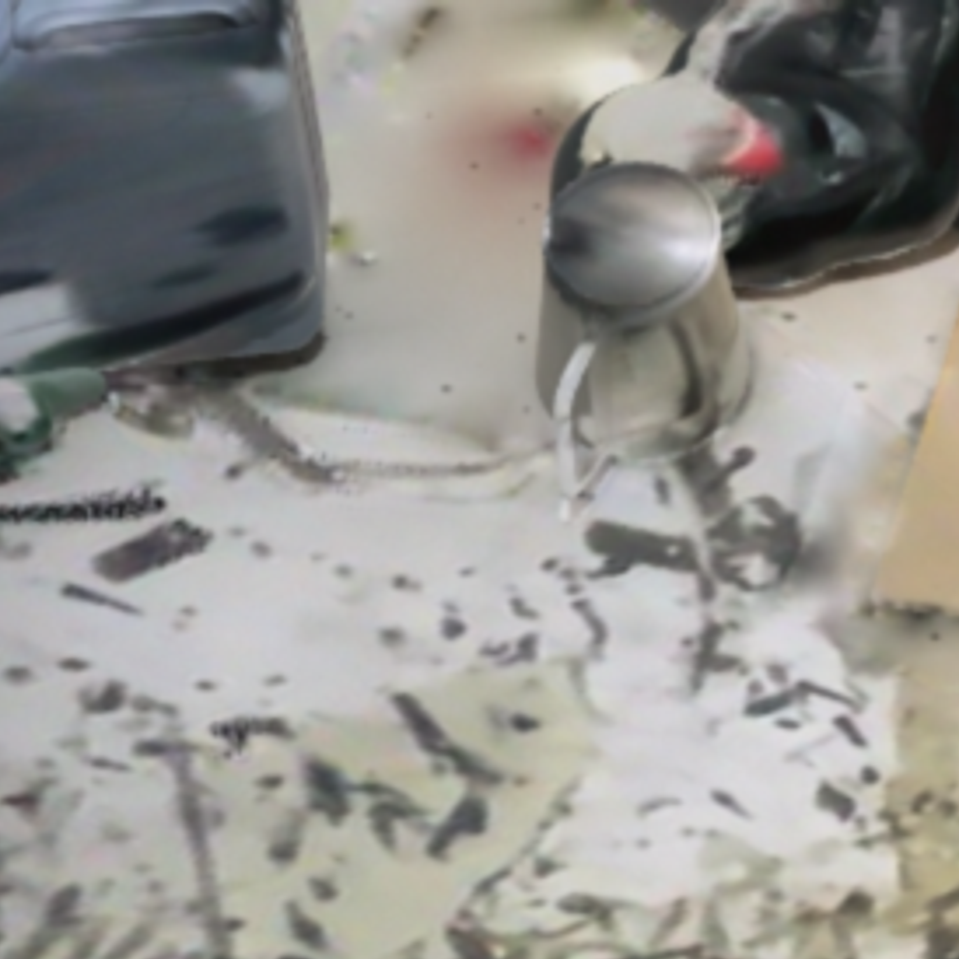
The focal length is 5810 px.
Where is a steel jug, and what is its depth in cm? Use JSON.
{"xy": [663, 278], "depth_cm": 261.8}
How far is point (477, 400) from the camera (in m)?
2.71
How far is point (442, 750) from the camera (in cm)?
260.6
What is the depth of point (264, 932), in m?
2.56
